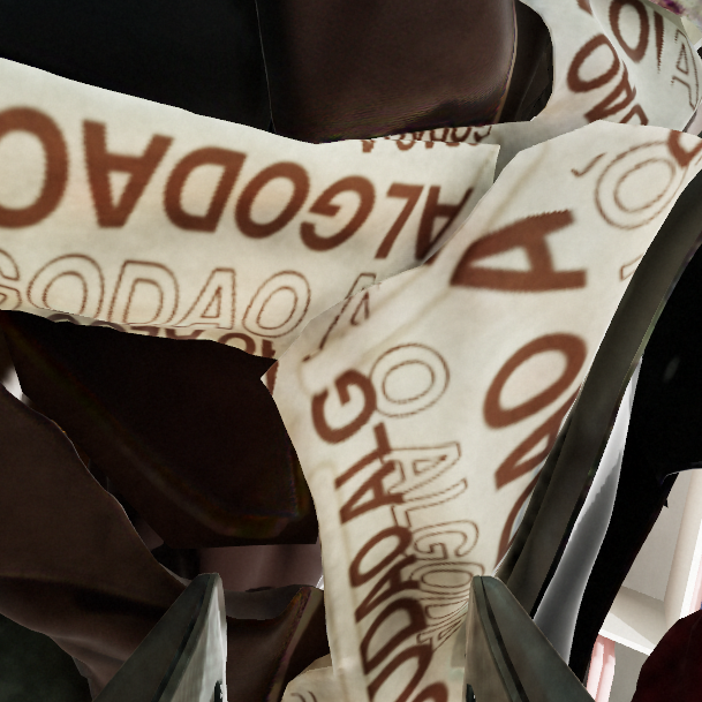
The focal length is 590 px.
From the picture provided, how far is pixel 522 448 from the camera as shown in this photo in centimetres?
9.1

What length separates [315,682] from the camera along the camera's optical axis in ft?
0.374

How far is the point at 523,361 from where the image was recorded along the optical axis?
84mm

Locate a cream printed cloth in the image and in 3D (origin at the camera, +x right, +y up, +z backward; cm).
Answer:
[119, 204], at (-3.1, 2.0, -7.8)

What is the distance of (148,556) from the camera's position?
102 mm

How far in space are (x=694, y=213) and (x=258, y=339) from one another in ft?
0.224

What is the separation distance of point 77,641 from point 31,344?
0.181 ft

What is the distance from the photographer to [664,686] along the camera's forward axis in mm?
148

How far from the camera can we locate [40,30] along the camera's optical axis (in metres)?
0.073

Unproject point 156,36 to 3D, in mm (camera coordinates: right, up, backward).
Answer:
(-30, 48, -84)

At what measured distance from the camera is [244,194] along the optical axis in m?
0.079

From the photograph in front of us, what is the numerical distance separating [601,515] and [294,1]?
0.097m

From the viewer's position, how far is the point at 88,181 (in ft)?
0.237

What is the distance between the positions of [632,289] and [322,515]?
2.29 inches

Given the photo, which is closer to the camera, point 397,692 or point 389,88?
point 389,88

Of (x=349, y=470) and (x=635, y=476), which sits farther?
(x=635, y=476)

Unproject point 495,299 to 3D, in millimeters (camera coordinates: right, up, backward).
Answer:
(20, 8, -82)
